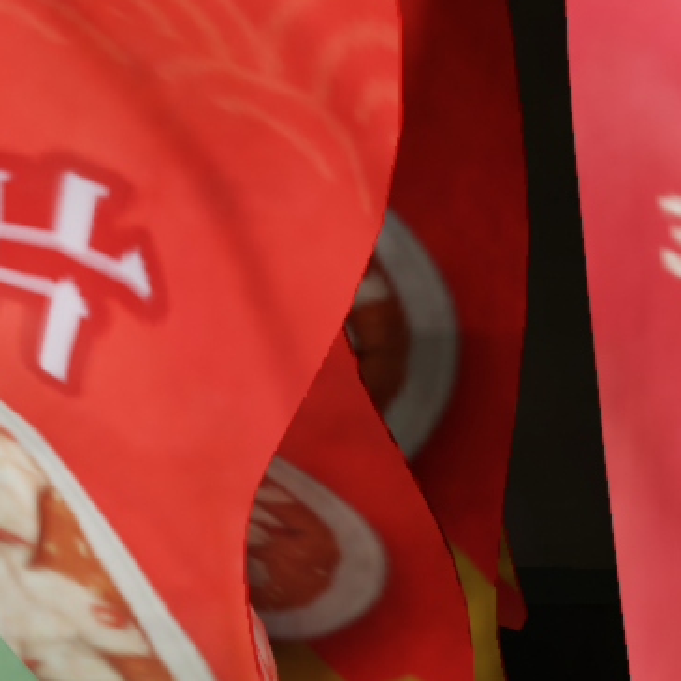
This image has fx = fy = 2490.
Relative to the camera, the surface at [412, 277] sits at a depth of 36.6 cm.
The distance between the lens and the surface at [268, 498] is 35.4 cm.
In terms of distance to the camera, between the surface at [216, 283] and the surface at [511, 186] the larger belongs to the surface at [511, 186].
